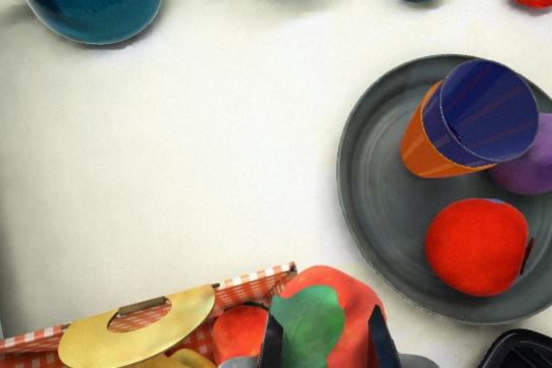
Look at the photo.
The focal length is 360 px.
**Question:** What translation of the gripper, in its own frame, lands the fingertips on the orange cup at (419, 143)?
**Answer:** 3.2in to the right; 2.2in up; 6.3in forward

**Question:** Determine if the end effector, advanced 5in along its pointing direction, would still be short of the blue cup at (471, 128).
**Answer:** Yes

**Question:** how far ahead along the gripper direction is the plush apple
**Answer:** 5.1in

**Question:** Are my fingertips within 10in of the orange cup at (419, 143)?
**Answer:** Yes

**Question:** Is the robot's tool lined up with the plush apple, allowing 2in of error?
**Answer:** No

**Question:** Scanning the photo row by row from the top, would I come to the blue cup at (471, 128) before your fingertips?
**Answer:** Yes

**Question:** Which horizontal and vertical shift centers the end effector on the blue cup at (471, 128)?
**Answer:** 5.5in to the right; 2.6in up

